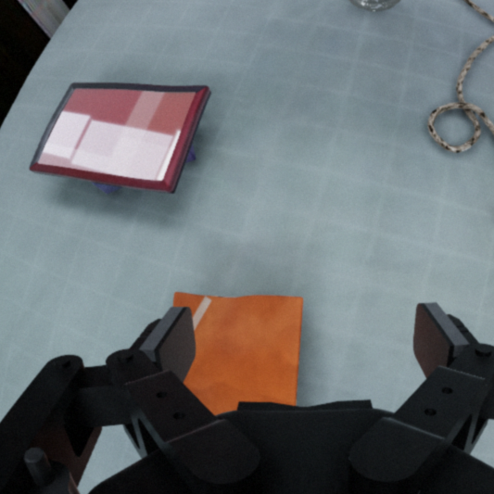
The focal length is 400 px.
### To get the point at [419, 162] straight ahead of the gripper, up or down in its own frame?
up

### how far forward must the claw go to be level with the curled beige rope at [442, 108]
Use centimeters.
19

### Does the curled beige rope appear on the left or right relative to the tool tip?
right

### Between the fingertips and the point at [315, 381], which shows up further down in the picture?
The point at [315, 381].

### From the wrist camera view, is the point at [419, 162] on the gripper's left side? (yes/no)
No.

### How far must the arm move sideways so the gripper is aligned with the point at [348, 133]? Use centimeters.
right by 4

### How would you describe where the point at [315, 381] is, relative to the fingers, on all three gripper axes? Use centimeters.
right by 1 / down by 9 / forward by 10

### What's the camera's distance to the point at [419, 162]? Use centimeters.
31

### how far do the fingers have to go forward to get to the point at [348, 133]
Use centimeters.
19

